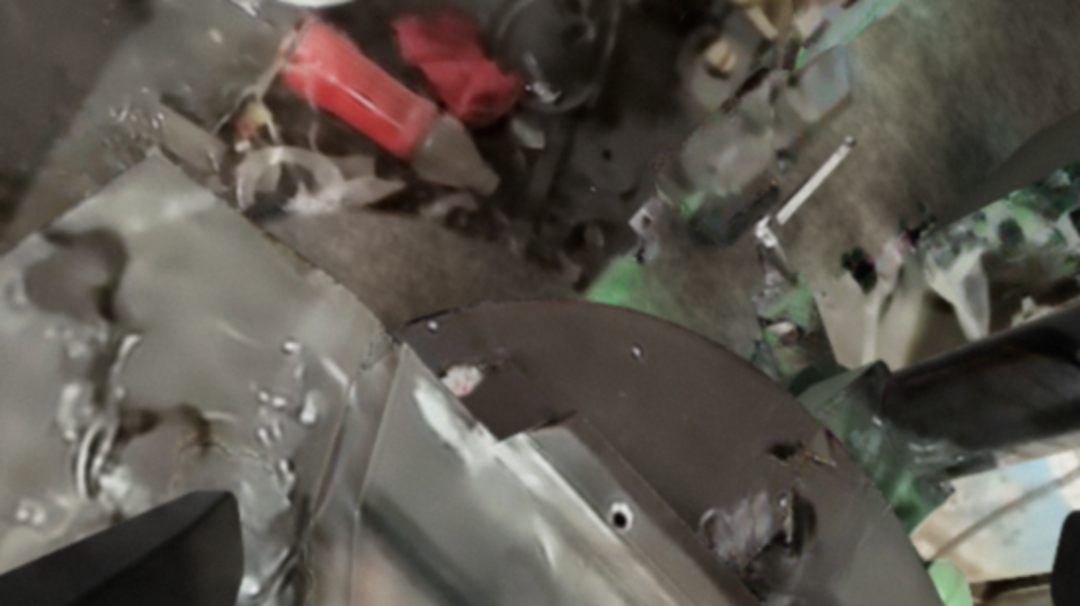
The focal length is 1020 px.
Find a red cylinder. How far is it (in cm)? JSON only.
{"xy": [342, 67], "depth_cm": 99.6}
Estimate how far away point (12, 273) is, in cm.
25.0
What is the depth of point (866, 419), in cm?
49.9
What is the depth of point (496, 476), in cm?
26.8
